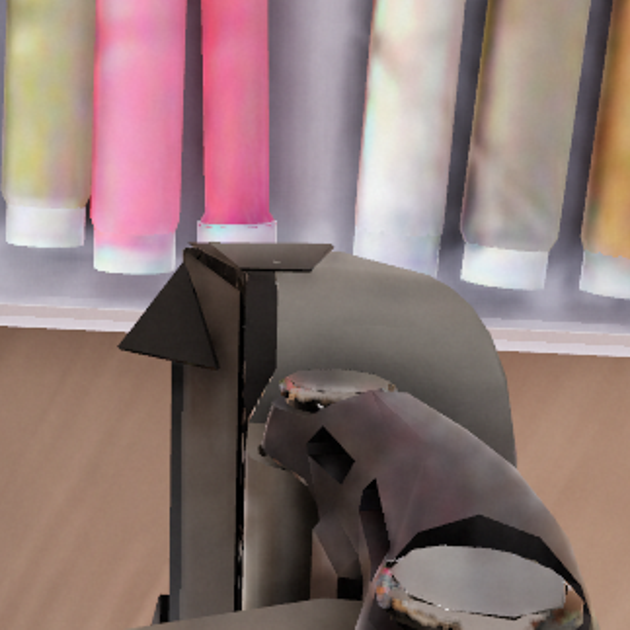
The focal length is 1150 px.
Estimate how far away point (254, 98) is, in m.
0.169
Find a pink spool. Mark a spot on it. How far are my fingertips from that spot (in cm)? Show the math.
Where the fingertips would meet: at (68, 473), depth ≈ 13.4 cm
Pink spool: at (153, 186), depth ≈ 16.8 cm
Ahead = object depth - fingertip depth = 16.8 - 13.4 = 3.4 cm
Right of the fingertips ≈ 0.9 cm
Down from the fingertips ≈ -3.6 cm
Distance = sqrt(ahead^2 + right^2 + down^2) = sqrt(3.4^2 + 0.9^2 + (-3.6)^2) = 5.0 cm
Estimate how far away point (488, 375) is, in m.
0.086
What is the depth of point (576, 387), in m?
0.215
